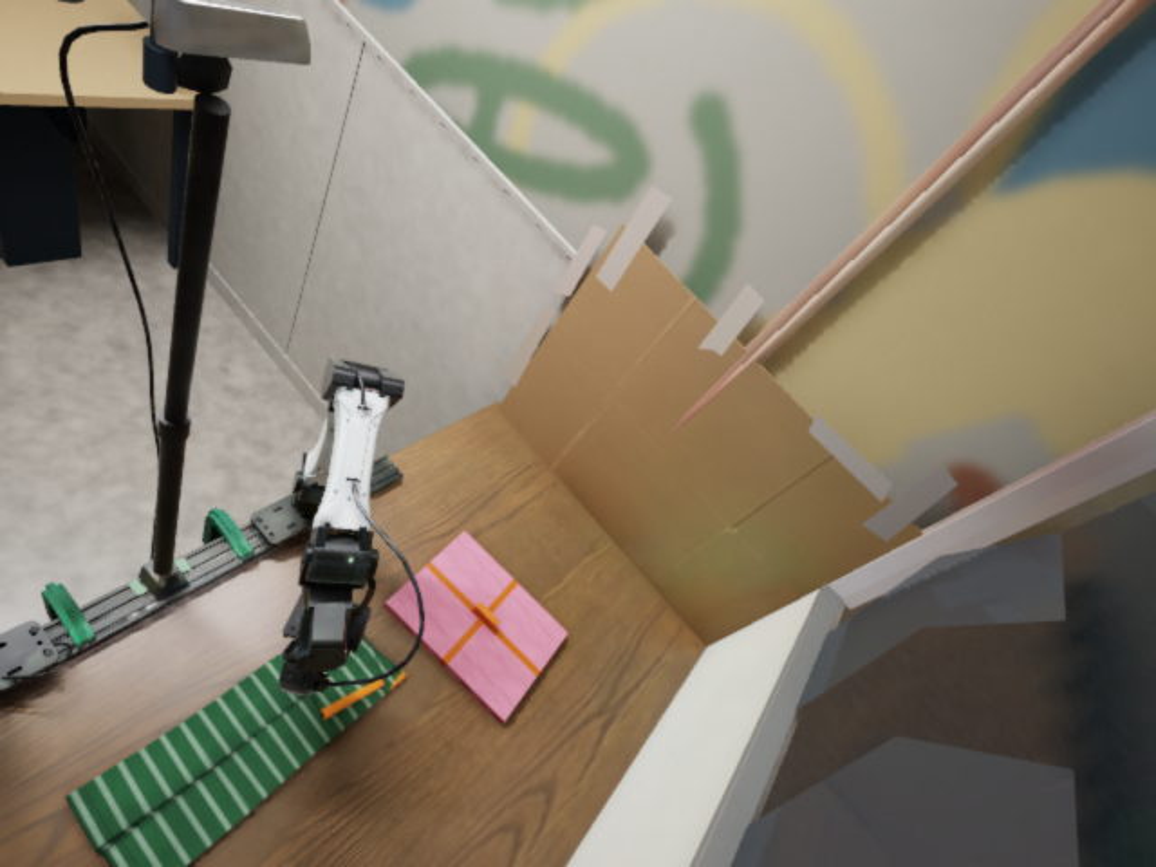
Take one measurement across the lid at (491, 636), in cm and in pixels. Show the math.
Actual size ≈ 30.6 cm
Edge pixels: (422, 567), (534, 678)
Size in pixels = √((534 - 422)² + (678 - 567)²) = 158 px
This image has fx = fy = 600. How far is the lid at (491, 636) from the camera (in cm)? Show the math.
Distance = focal length × actual size / size in pixels = 600 × 30.6 / 158 = 116.2 cm
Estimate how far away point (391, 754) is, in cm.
97.7
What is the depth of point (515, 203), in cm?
130.1
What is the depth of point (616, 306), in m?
1.23
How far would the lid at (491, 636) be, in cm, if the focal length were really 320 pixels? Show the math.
Distance = focal length × actual size / size in pixels = 320 × 30.6 / 158 = 62.0 cm
